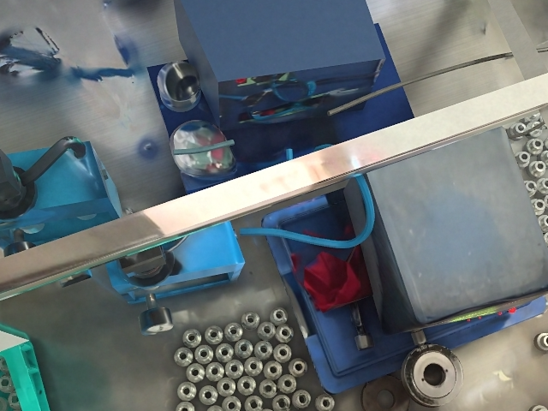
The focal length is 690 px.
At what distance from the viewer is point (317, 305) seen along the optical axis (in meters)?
1.051

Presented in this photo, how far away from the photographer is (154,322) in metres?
0.891

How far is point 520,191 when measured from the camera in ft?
3.107

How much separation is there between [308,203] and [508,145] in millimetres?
314

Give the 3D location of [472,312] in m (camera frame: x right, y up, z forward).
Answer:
(0.260, -0.141, 0.904)

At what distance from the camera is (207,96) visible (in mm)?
1115

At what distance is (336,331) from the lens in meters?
1.041

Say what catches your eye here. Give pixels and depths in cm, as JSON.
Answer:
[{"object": "blue hose", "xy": [306, 239], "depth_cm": 95.5}, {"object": "thin grey strip", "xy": [478, 61], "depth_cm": 105.8}, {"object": "red rag", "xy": [327, 287], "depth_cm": 101.8}, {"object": "steel ring", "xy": [422, 372], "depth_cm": 100.1}, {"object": "bushing", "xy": [284, 388], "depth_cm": 106.1}]

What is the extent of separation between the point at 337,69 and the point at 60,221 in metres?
0.516

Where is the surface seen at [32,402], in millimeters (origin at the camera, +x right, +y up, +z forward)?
(-330, -268, 938)

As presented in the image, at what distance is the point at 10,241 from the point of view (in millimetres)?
1056

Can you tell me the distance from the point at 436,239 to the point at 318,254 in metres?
0.214

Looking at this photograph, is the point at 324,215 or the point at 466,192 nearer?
the point at 466,192

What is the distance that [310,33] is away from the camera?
99.2cm

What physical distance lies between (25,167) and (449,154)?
22.77 inches

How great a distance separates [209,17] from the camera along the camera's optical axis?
0.989m

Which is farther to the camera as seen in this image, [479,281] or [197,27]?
[197,27]

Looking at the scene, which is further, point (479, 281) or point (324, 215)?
point (324, 215)
